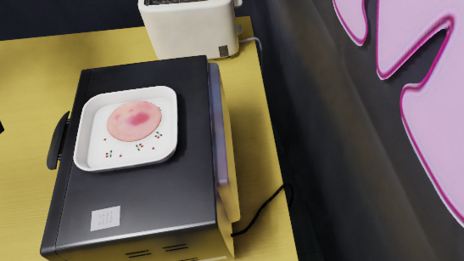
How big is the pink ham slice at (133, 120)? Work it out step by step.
Actual span ≈ 8.3 cm
Endpoints: (109, 133), (158, 108)
Span in pixels = sqrt((158 - 109)^2 + (133 - 108)^2) = 55 px
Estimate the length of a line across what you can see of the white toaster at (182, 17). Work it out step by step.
Actual span ≈ 22.0 cm
Endpoints: (141, 17), (235, 17)
Span in pixels = 235 - 141 = 94 px
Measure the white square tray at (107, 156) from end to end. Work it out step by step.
Actual span ≈ 14.9 cm
Endpoints: (77, 136), (177, 122)
Span in pixels = sqrt((177 - 77)^2 + (136 - 122)^2) = 101 px
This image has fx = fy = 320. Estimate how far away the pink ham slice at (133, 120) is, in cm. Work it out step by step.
Depth = focal length * actual span / span in pixels = 320 * 8.3 / 55 = 48.3 cm
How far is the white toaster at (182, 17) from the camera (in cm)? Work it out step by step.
Depth = focal length * actual span / span in pixels = 320 * 22.0 / 94 = 74.9 cm
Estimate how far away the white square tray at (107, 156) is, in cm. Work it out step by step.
Depth = focal length * actual span / span in pixels = 320 * 14.9 / 101 = 47.2 cm
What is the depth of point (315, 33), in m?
0.619
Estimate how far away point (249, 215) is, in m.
0.635
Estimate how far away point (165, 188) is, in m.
0.445
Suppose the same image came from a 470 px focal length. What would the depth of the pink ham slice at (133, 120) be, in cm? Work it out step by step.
Depth = focal length * actual span / span in pixels = 470 * 8.3 / 55 = 70.9 cm
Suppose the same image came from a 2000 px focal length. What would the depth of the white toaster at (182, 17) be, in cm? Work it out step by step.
Depth = focal length * actual span / span in pixels = 2000 * 22.0 / 94 = 468.1 cm
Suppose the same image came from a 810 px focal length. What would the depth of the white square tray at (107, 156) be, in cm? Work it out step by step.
Depth = focal length * actual span / span in pixels = 810 * 14.9 / 101 = 119.5 cm
